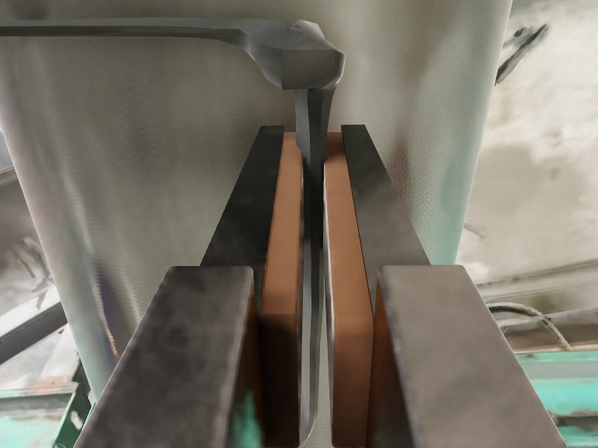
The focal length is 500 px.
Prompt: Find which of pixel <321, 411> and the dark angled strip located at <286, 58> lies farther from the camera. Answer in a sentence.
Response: Between pixel <321, 411> and the dark angled strip located at <286, 58>, the greater distance from the camera belongs to pixel <321, 411>.

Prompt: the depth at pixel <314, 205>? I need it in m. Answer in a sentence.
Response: Along the camera's viewing axis, pixel <314, 205> is 0.071 m out.

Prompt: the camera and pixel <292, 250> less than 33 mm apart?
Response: no

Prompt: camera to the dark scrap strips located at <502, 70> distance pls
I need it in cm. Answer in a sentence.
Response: The camera sees the dark scrap strips located at <502, 70> at a depth of 96.5 cm.

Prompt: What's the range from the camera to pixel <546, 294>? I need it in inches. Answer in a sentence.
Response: The camera is separated from pixel <546, 294> by 47.7 in.

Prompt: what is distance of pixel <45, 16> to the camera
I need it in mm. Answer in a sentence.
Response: In this image, the depth of pixel <45, 16> is roughly 91 mm.

